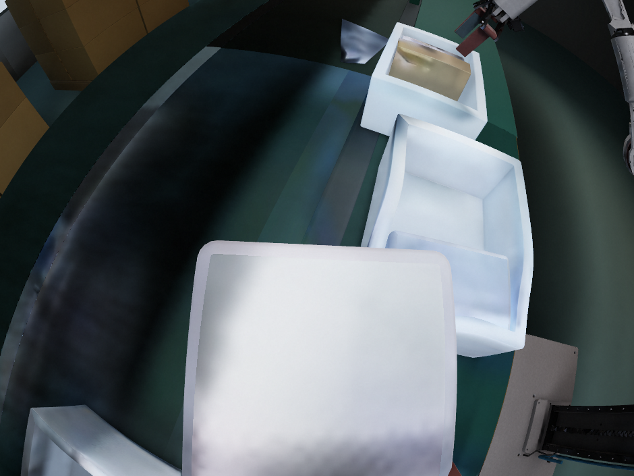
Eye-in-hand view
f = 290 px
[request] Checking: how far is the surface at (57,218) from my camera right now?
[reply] Close to 38.0 cm.
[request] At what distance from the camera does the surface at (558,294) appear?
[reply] Roughly 115.8 cm from the viewpoint.
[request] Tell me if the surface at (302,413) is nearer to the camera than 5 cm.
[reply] Nope.
